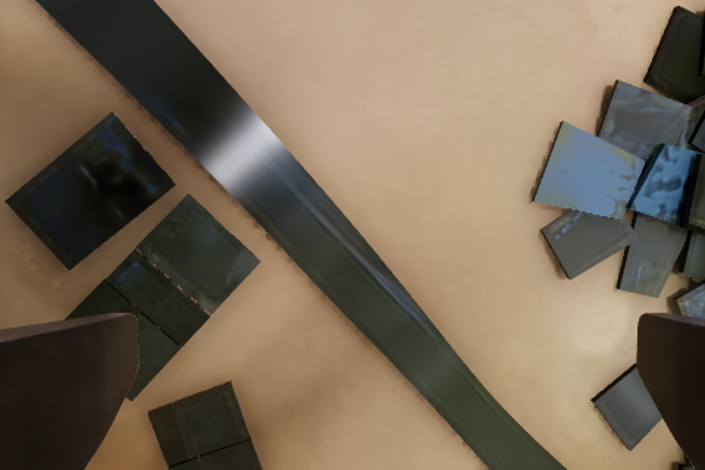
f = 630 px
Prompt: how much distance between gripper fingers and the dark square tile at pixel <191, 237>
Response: approx. 3.5 inches

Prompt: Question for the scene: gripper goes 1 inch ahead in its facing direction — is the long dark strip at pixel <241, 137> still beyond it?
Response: yes

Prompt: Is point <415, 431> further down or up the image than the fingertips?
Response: down

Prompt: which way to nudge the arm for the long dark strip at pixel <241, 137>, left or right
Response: left

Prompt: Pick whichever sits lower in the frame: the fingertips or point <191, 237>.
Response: the fingertips

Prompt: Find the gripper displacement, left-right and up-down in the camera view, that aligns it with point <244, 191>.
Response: 1.6 inches to the left, then 0.8 inches up

